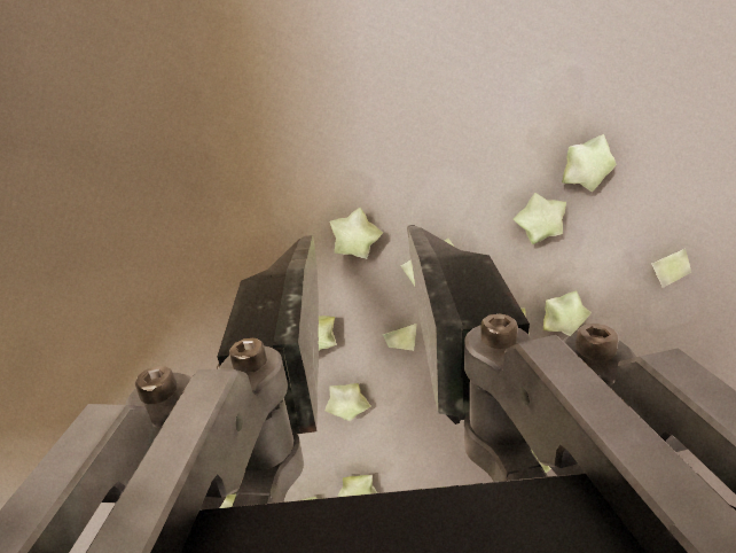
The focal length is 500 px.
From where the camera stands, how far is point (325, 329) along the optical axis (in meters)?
0.160

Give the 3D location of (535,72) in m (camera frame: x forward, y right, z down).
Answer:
(0.141, 0.047, -0.057)

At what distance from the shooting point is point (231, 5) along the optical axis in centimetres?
13.0

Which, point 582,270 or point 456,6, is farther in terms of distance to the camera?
point 582,270

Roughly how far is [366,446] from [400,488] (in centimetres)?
2.5

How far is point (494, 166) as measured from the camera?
0.151m

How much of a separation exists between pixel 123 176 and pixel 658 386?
14.4cm

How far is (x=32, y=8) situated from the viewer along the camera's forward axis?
0.420ft

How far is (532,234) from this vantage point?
0.498ft

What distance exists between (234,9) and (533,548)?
137mm

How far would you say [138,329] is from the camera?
6.52 inches

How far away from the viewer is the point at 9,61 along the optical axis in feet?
0.435

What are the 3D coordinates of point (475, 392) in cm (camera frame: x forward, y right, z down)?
(7.8, 1.6, 1.8)

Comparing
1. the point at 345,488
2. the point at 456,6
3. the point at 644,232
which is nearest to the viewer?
the point at 456,6

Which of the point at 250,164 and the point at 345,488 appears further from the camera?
the point at 345,488

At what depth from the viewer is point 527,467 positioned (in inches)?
2.96

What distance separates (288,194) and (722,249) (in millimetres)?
140
